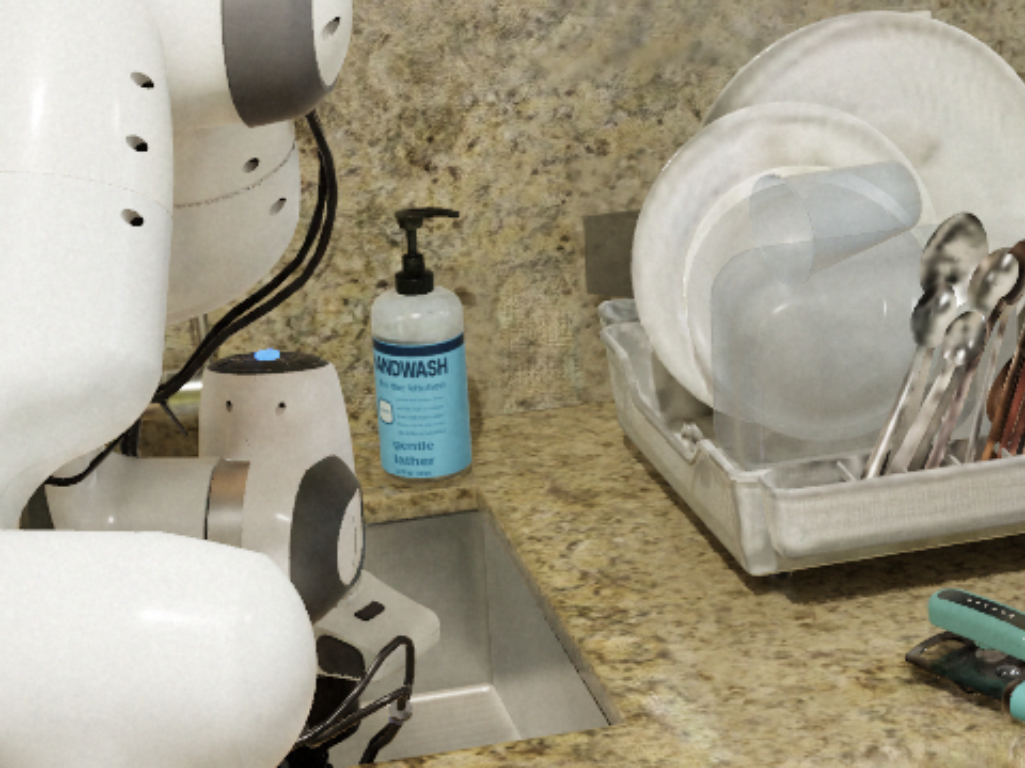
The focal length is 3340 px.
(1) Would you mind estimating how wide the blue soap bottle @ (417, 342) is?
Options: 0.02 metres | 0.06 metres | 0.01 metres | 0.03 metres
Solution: 0.06 metres
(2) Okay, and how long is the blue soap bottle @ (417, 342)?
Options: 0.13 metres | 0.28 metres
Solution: 0.13 metres
